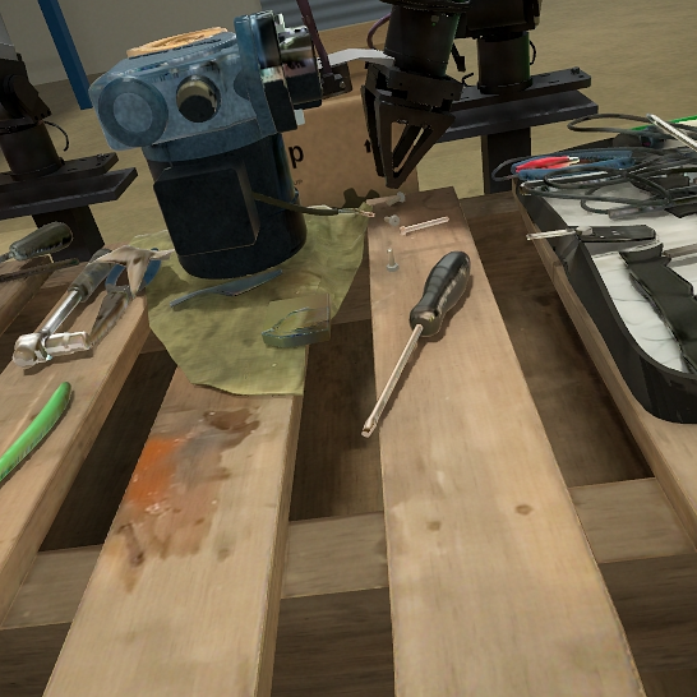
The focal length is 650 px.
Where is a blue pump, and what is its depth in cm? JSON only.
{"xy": [240, 229], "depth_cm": 51.9}
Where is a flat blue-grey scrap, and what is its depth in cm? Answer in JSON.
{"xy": [244, 287], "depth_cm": 55.4}
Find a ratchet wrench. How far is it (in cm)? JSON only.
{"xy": [46, 341], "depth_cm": 51.2}
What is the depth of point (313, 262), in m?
0.597
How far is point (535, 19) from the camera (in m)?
0.748
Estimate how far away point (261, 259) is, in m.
0.576
